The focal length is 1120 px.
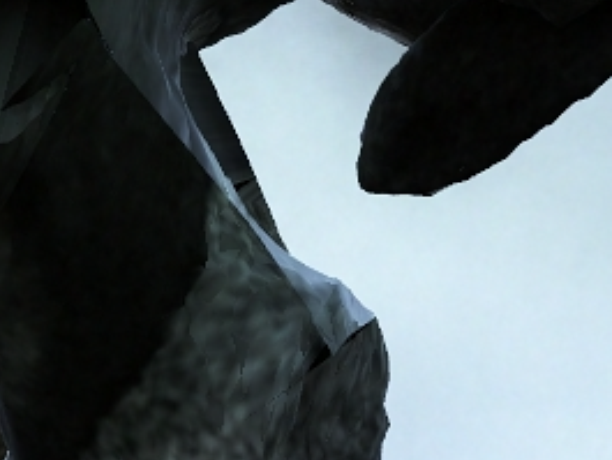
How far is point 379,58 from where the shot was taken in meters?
0.228

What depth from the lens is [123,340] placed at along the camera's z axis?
0.348ft

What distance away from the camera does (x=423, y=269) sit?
244 millimetres

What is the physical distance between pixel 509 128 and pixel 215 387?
63mm

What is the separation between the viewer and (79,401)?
0.108m

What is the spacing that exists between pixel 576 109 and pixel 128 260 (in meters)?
0.151

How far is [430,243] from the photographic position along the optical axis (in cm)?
24.2

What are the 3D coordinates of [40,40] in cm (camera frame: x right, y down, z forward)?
(-2.3, -1.6, 9.6)

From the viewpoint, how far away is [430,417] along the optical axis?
257mm

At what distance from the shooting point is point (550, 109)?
0.147m

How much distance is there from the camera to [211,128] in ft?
0.408

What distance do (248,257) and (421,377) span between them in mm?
147

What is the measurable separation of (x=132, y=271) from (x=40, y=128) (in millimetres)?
19

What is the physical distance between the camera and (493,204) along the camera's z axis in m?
0.240

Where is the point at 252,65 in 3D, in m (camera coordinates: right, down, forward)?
(-0.011, -0.033, 0.227)

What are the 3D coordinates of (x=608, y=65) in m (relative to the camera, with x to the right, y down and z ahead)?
(0.037, -0.020, 0.142)
